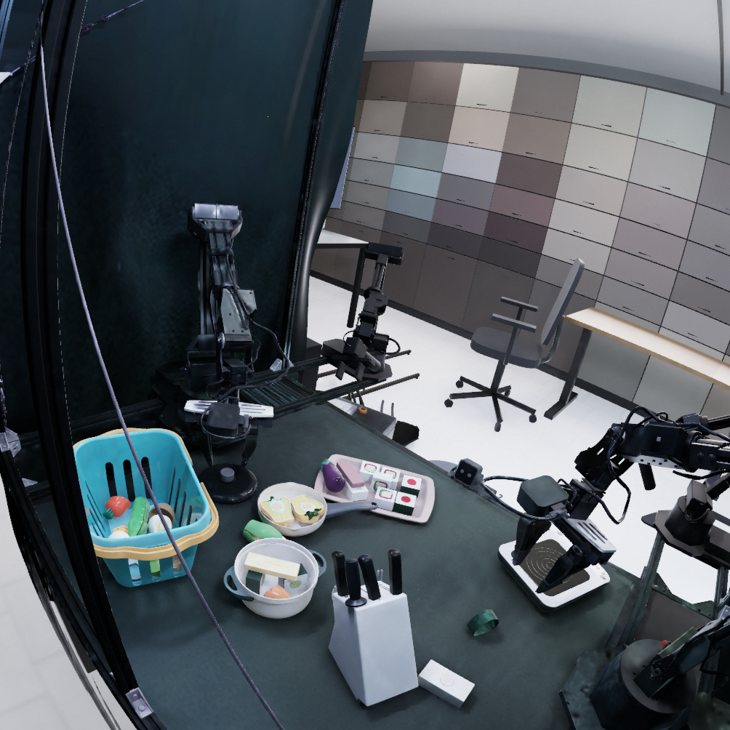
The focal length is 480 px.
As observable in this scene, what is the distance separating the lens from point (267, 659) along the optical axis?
519 mm

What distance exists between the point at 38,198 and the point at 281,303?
1015mm

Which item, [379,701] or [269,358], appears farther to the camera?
[269,358]

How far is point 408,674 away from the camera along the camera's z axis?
19.25 inches

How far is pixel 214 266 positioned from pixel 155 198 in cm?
25.0

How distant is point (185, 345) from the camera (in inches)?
43.70

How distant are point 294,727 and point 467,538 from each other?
468 mm

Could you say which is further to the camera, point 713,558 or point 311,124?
point 311,124

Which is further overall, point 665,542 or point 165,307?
point 165,307

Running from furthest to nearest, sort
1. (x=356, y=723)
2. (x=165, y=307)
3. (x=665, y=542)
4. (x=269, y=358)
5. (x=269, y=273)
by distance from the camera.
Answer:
(x=269, y=358), (x=269, y=273), (x=165, y=307), (x=665, y=542), (x=356, y=723)

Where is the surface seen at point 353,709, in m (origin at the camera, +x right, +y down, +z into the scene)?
(-0.016, 0.415, 0.471)

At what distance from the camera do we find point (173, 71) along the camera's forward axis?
749 mm

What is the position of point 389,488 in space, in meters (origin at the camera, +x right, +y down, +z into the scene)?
(0.045, 0.231, 0.872)

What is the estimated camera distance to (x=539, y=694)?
508mm

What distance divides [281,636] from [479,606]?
0.31m

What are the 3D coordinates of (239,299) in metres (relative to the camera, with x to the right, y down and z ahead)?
(-0.209, -0.110, 0.772)

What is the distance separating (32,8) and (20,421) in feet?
2.51

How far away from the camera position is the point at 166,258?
101.1 cm

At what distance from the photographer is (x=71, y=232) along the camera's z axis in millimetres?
731

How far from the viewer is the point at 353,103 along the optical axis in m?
1.13

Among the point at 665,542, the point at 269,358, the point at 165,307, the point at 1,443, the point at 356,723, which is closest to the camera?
the point at 356,723

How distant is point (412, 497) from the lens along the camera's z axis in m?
0.85

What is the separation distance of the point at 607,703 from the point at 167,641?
0.57 meters
